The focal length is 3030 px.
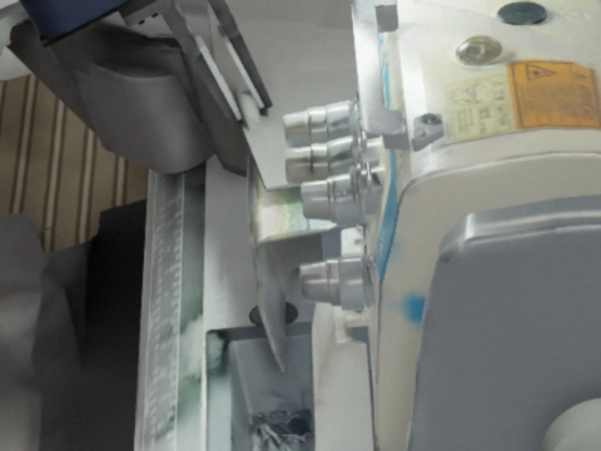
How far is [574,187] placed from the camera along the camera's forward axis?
4.391 feet

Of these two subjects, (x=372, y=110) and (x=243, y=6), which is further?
(x=243, y=6)

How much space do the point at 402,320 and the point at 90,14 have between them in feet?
0.984

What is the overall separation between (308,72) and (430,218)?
1.187ft

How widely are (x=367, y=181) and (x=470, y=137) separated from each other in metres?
0.069

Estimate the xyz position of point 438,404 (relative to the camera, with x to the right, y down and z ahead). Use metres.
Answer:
(0.062, 0.080, 1.363)

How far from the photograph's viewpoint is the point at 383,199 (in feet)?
4.584

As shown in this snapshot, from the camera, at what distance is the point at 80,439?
1.829 m

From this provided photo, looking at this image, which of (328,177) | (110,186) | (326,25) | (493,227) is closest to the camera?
(493,227)

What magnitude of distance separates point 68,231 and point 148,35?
353 mm

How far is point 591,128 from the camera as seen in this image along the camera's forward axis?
1351 mm

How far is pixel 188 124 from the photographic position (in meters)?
1.797

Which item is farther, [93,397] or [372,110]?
[93,397]

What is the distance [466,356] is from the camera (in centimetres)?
135.0

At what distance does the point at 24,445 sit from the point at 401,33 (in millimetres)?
486

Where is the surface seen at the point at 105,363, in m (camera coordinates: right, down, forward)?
(-0.122, 0.086, 1.895)

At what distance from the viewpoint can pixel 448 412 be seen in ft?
4.479

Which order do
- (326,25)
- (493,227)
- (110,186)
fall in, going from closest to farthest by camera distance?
(493,227) → (326,25) → (110,186)

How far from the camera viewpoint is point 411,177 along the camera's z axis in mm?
1340

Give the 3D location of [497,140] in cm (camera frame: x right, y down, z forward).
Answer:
(8.7, -3.7, 134.6)

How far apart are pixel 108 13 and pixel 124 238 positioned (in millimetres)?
451

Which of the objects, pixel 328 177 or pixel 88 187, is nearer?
pixel 328 177

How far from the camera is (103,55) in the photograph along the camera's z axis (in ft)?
5.903
